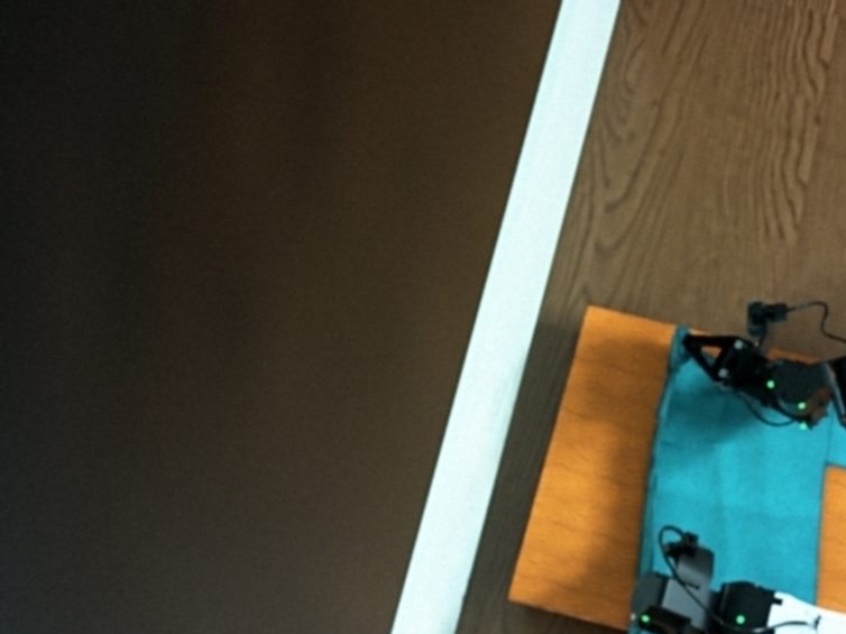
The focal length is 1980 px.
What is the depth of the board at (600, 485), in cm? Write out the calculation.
Real size ≈ 43.5 cm
Edges: (568, 614), (642, 318)
Size in pixels = sqrt((642 - 568)^2 + (614 - 318)^2) = 305 px
Distance from the camera = focal length * real size / size in pixels = 1980 * 43.5 / 305 = 282.4 cm
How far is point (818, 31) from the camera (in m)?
3.07
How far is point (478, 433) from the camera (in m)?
2.61
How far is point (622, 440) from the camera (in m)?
2.75
